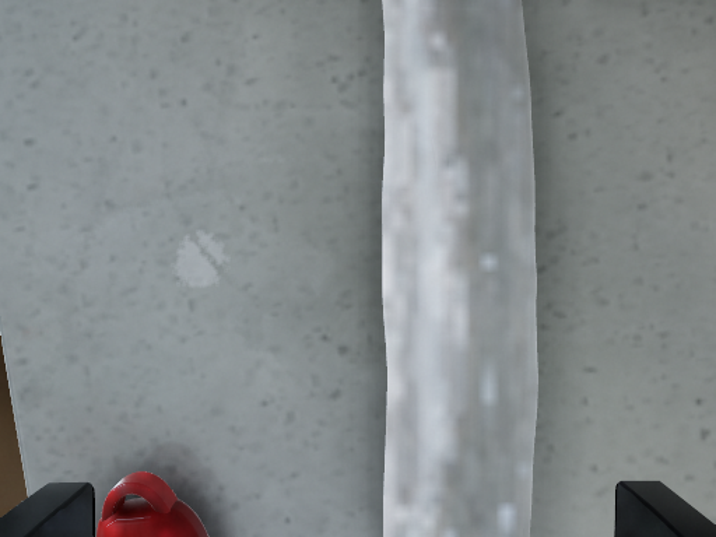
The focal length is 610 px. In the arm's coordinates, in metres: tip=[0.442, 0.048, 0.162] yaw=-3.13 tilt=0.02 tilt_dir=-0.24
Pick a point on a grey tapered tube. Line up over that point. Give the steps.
Grey tapered tube: pixel (467, 160)
Going straight down, the gripper lands at: (359, 385)
Offset right in the picture ≈ 0.029 m
Offset up in the picture ≈ 0.071 m
Picture right, in the arm's axes = (cos(yaw), sin(yaw)) = (cos(-3.13), sin(-3.13)) = (-1.000, -0.012)
Picture up, in the arm's axes = (-sin(yaw), cos(yaw)) = (0.012, -1.000)
Move = offset right × picture right + offset up × picture up = 0.029 × (-1.000, -0.012) + 0.071 × (0.012, -1.000) = (-0.028, -0.071) m
New position = tip + move = (0.442, 0.048) + (-0.028, -0.071) = (0.414, -0.023) m
Length of the move = √((-0.028)² + (-0.071)²) = 0.076 m
Lined up before moving (within 0.02 m)? 0.076 ≥ 0.02, so no
